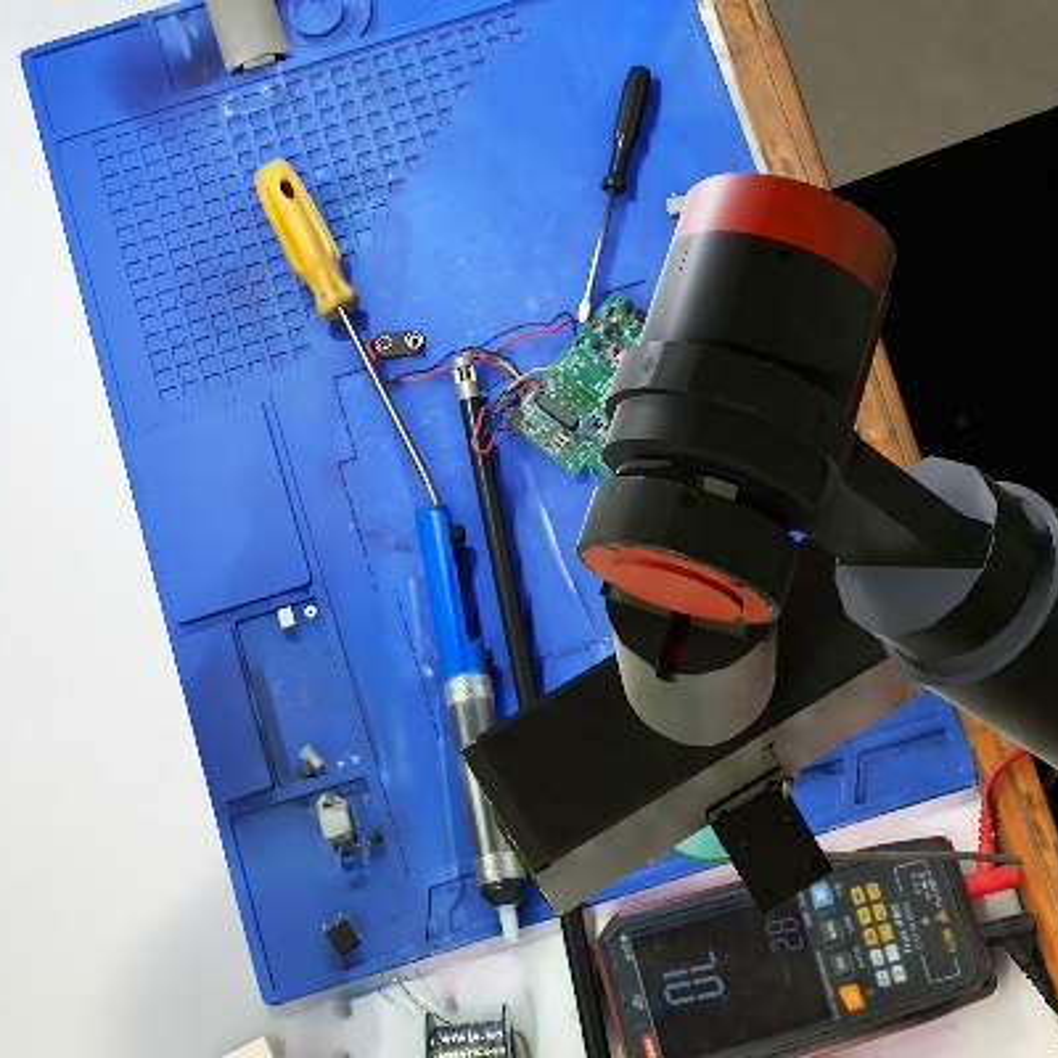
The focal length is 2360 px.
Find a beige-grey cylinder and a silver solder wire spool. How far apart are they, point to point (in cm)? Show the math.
Beige-grey cylinder: at (249, 43), depth ≈ 104.7 cm
Silver solder wire spool: at (488, 1032), depth ≈ 89.3 cm
Offset across the image ≈ 42.1 cm
Depth offset = 104.7 - 89.3 = 15.4 cm
Distance = √(offset across the image² + depth offset²) = √(42.1² + 15.4²) = 44.8 cm
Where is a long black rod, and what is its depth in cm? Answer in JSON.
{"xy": [525, 673], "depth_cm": 94.5}
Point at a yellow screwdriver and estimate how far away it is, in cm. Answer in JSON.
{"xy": [281, 204], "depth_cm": 100.8}
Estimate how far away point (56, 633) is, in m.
0.983
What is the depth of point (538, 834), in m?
0.678
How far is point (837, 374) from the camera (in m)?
0.555
